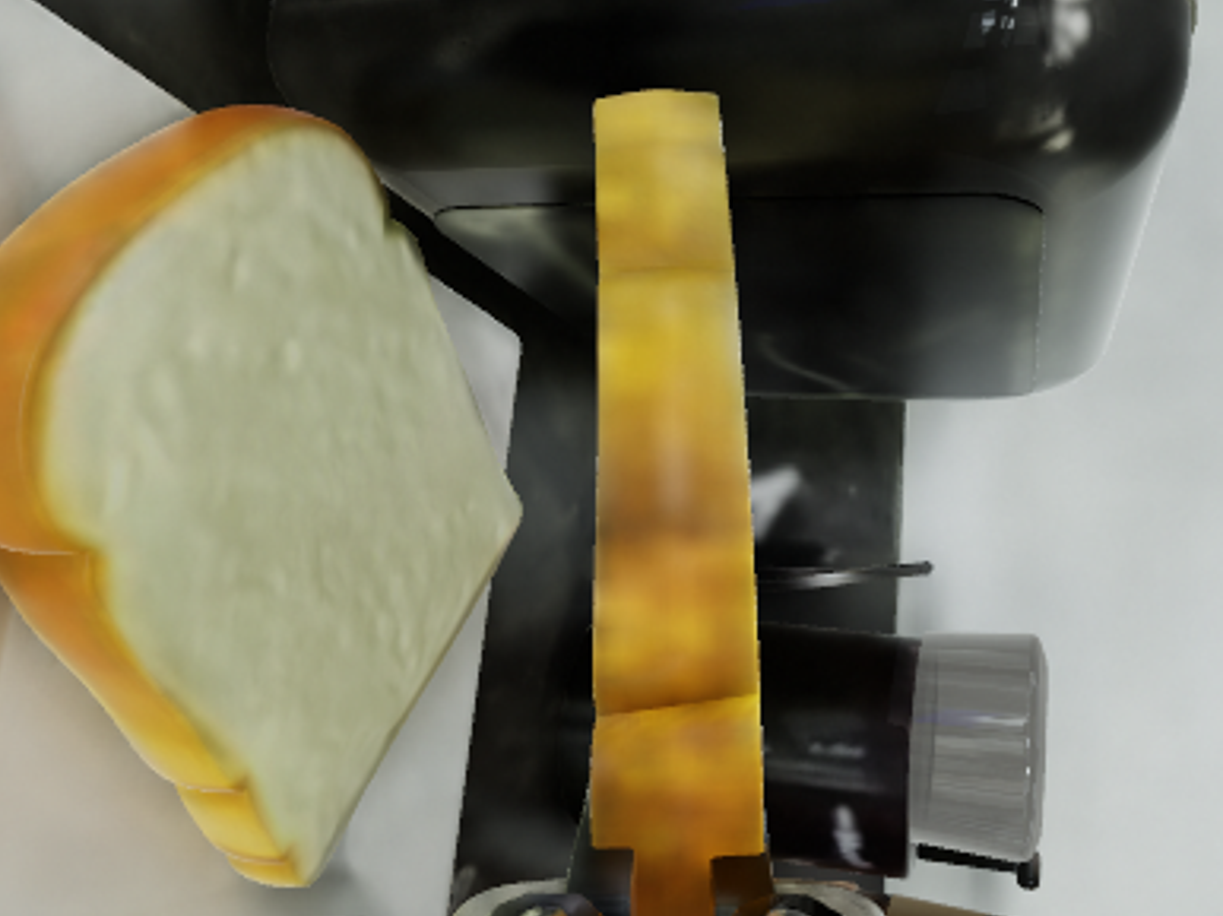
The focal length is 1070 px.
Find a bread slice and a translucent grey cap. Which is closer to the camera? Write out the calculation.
Bread slice: pixel (670, 369), depth: about 14.8 cm
Translucent grey cap: pixel (974, 702), depth: about 35.6 cm
Depths: 14.8 < 35.6
Closer: bread slice
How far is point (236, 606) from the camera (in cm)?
19.0
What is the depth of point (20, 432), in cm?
14.6
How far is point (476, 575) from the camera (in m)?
0.27
